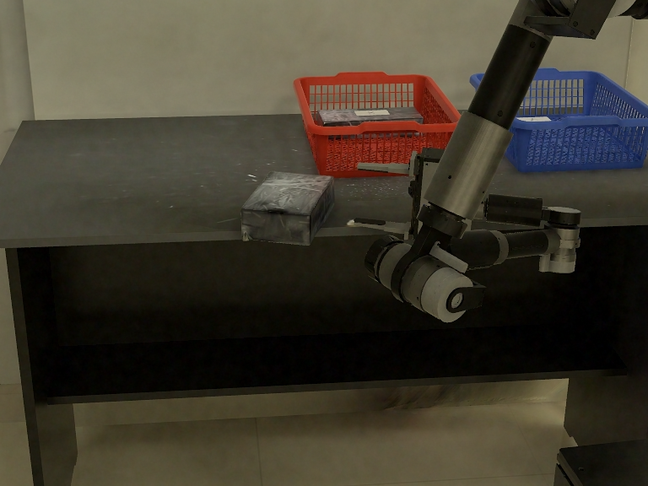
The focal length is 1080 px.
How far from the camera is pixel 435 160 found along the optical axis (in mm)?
1540

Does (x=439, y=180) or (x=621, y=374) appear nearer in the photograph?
(x=439, y=180)

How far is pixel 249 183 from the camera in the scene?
182.0 centimetres

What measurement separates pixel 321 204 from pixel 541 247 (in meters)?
0.34

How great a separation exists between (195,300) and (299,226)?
0.60 meters

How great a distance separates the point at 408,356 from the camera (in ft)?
6.85

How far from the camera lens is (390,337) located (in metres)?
2.16

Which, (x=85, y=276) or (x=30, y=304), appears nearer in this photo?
(x=30, y=304)

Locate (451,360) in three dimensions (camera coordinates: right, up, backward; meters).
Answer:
(0.246, -0.227, -2.075)

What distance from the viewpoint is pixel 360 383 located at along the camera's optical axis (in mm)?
2002

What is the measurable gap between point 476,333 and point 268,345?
421 mm

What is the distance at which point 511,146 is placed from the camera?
75.07 inches

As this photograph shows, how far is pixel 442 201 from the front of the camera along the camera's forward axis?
4.154 feet

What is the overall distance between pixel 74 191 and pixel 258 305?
0.49 m

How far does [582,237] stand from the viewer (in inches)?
84.49

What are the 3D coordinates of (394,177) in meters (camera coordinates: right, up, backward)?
(0.121, 0.113, -1.853)

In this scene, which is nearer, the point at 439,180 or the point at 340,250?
the point at 439,180
